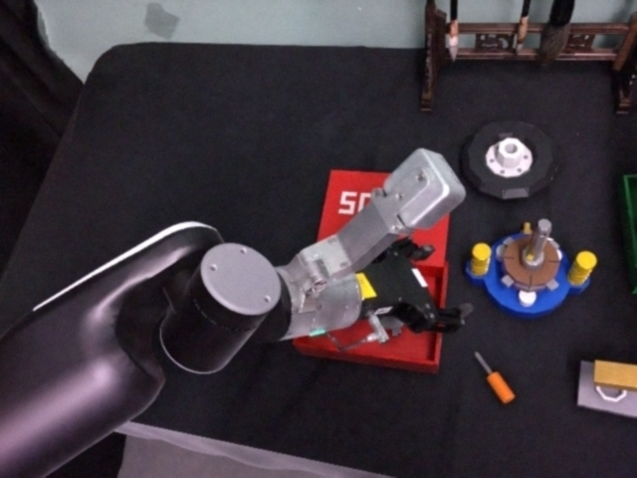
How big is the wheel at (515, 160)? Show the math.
Real span ≈ 11.7 cm
Endpoints: (462, 167), (557, 156)
Span in pixels = √((557 - 462)² + (167 - 156)²) = 96 px
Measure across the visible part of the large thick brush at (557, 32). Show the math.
Real span ≈ 3.0 cm
Endpoints: (543, 28), (568, 35)
Span in pixels = √((568 - 543)² + (35 - 28)²) = 26 px
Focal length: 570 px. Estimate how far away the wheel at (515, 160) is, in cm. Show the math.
Distance from the camera = focal length · real span / span in pixels = 570 · 11.7 / 96 = 69.5 cm
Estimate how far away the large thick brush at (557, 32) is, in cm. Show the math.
Distance from the camera = focal length · real span / span in pixels = 570 · 3.0 / 26 = 65.8 cm
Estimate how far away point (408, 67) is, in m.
0.856
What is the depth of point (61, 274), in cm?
82.0
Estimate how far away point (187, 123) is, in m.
0.891
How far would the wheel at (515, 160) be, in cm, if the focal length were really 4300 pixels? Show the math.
Distance from the camera = focal length · real span / span in pixels = 4300 · 11.7 / 96 = 524.1 cm
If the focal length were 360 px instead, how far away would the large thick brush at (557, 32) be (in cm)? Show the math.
Distance from the camera = focal length · real span / span in pixels = 360 · 3.0 / 26 = 41.5 cm
